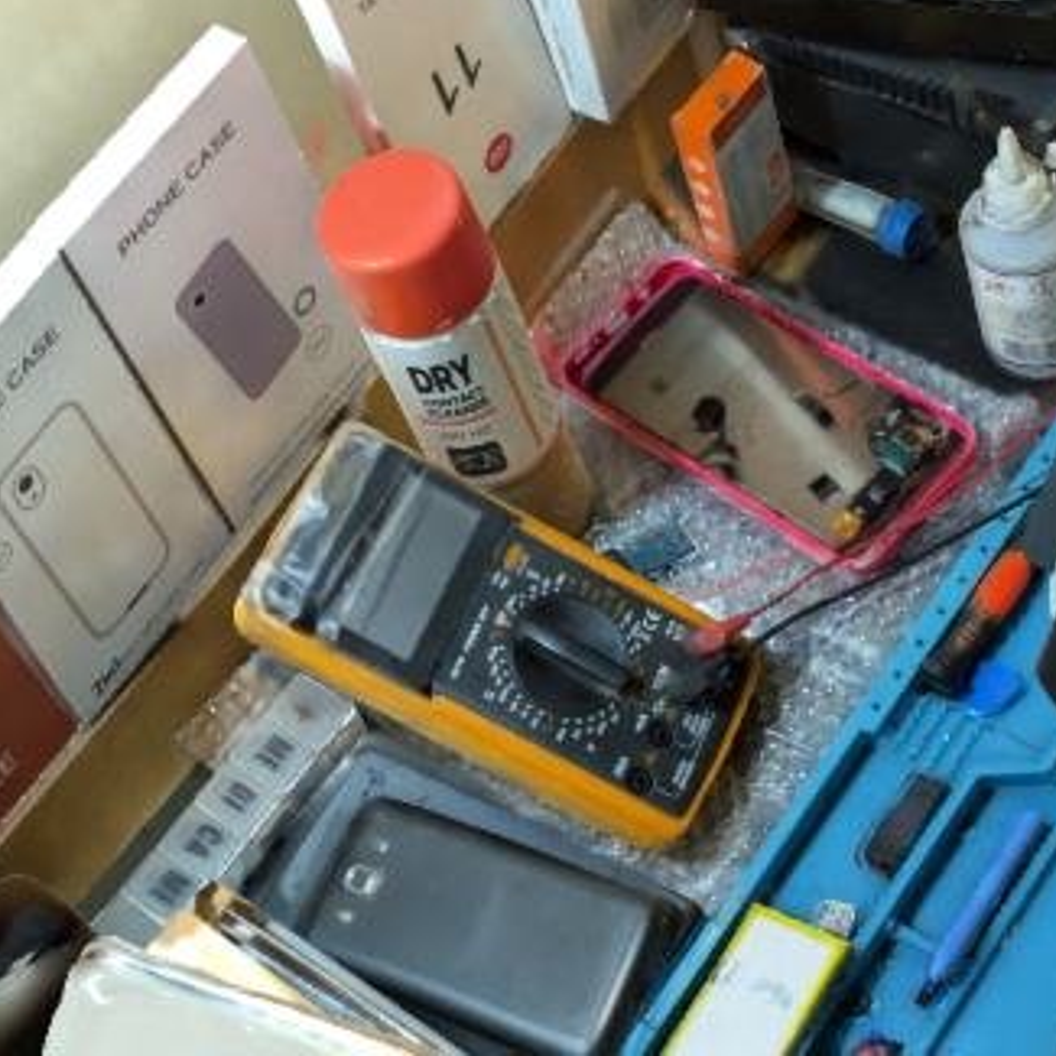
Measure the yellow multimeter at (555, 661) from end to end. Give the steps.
Real size ≈ 18.3 cm
Endpoints: (279, 523), (727, 748)
Apparent size = √((727 − 279)² + (748 − 523)²) = 501 px
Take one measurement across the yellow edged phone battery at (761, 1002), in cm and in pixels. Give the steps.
Real size ≈ 4.0 cm
Endpoints: (712, 972), (805, 1030)
Apparent size = √((805 − 712)² + (1030 − 972)²) = 110 px
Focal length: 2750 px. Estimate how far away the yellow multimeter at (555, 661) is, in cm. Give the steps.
Distance from the camera = focal length × real size ÷ apparent size = 2750 × 18.3 ÷ 501 = 100.4 cm
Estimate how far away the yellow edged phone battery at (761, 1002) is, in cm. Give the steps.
Distance from the camera = focal length × real size ÷ apparent size = 2750 × 4.0 ÷ 110 = 100.0 cm
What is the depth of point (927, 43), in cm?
108.3
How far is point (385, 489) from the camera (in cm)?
100.9
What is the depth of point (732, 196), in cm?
110.9
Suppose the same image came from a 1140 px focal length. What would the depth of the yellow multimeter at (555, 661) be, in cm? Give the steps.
Distance from the camera = focal length × real size ÷ apparent size = 1140 × 18.3 ÷ 501 = 41.6 cm
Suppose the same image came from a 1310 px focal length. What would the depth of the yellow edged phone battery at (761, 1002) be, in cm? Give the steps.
Distance from the camera = focal length × real size ÷ apparent size = 1310 × 4.0 ÷ 110 = 47.6 cm
